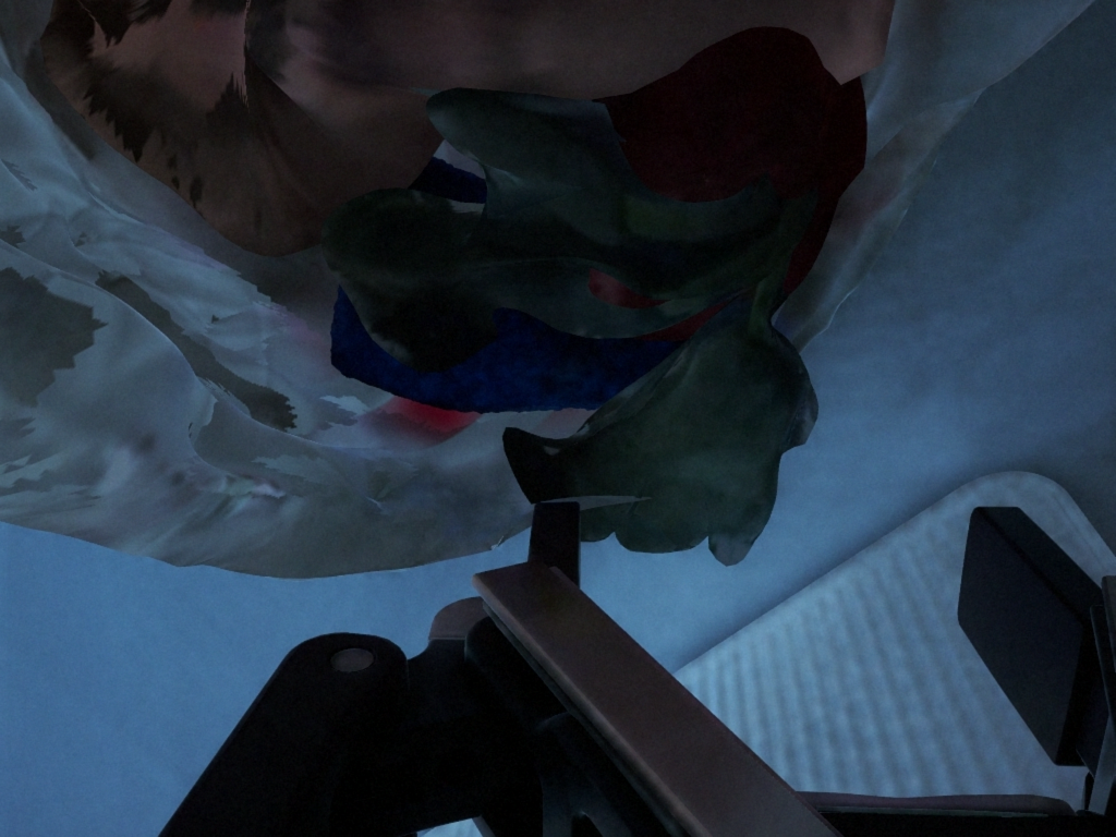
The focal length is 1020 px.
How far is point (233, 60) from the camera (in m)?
0.198
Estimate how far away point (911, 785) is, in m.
0.211
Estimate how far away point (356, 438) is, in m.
0.262
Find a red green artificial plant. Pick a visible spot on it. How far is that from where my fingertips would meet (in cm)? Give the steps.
Where the fingertips would meet: at (765, 543), depth ≈ 17.1 cm
Red green artificial plant: at (730, 235), depth ≈ 20.8 cm
Forward = object depth - fingertip depth = 20.8 - 17.1 = 3.7 cm
Right of the fingertips ≈ 0.0 cm
Down from the fingertips ≈ -5.8 cm
Straight-line distance = sqrt(forward^2 + right^2 + down^2) = sqrt(3.7^2 + 0.0^2 + (-5.8)^2) = 6.9 cm
